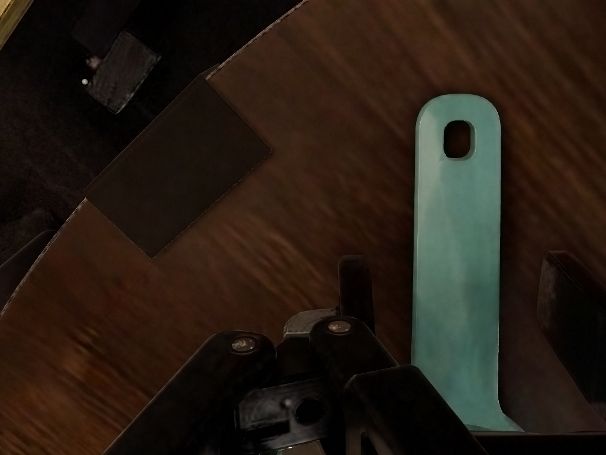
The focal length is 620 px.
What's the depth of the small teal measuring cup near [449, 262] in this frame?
16.1 centimeters

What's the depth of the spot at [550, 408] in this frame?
19.6 centimeters

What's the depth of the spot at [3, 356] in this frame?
20.1 centimeters

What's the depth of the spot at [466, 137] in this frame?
16.7 centimeters

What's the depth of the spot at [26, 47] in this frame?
123.6 centimeters

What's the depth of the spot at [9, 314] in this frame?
19.5 centimeters

